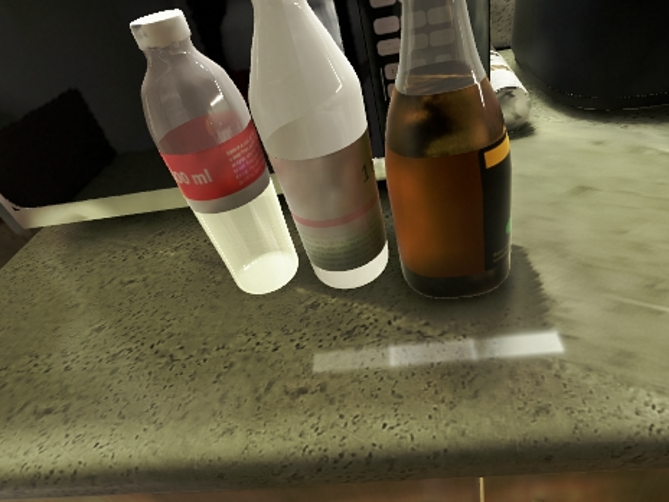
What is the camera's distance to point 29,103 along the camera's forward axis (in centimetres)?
35.9

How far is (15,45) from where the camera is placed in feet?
1.075

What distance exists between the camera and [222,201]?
27.2 centimetres

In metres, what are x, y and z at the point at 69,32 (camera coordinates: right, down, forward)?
(-0.192, -0.161, 0.316)

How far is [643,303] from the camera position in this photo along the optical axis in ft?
0.814

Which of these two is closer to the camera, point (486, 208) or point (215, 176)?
point (486, 208)

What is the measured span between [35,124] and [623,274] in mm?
472

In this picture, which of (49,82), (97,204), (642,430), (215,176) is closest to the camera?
(642,430)

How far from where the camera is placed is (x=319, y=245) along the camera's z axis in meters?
0.290

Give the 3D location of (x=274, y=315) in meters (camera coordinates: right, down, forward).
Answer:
(-0.042, 0.046, 0.317)

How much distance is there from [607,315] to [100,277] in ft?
1.354

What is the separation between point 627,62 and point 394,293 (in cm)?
32.1

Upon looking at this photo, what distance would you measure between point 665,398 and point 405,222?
16.2cm

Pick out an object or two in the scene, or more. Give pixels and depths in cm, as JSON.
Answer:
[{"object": "plastic bottle", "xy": [338, 175], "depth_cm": 25.0}]

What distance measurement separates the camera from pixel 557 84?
42.8cm

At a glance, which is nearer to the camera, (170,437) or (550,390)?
(550,390)

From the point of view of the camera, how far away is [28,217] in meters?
0.447

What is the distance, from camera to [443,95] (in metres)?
0.206
